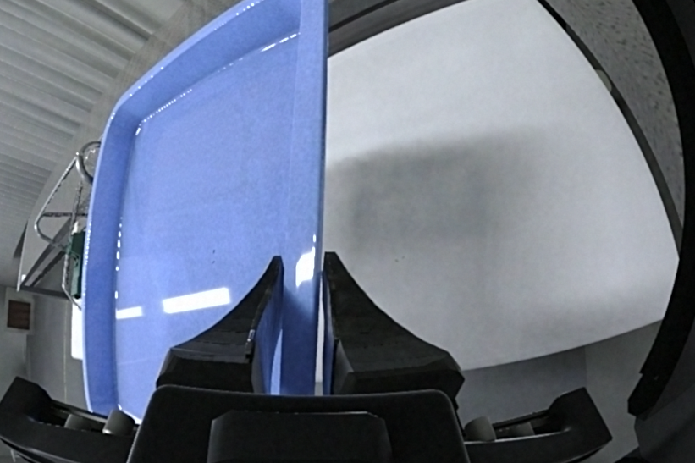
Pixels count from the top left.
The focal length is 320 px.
What lateral offset do the fingertips have to make up to be aligned with the silver mesh rack at pixel <89, 146>?
Left by 10.0 inches.
How far is the silver mesh rack at pixel <89, 146> in front of your fingers, counting only the direction they point?
~8.5 inches.
